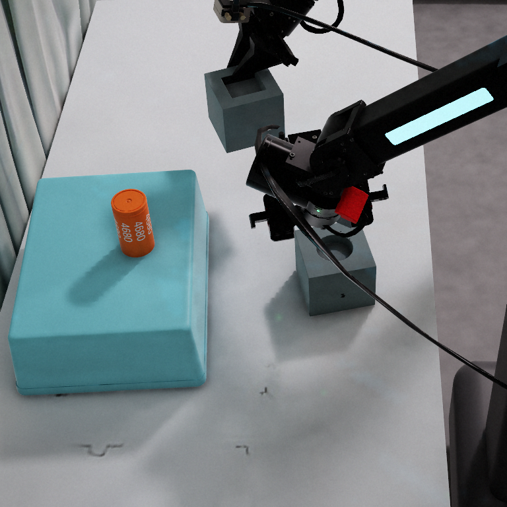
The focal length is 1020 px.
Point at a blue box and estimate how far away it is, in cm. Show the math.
Position in the image: (145, 309)
Edge pixels: (17, 287), (207, 277)
Size in pixels = √((207 - 17)² + (287 - 277)²) = 190 px
True size ≈ 26.0 cm
Depth = focal length · true size / size in pixels = 1020 · 26.0 / 190 = 139.6 cm
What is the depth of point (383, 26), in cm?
188.1
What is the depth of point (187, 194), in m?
1.44
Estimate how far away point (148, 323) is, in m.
1.28
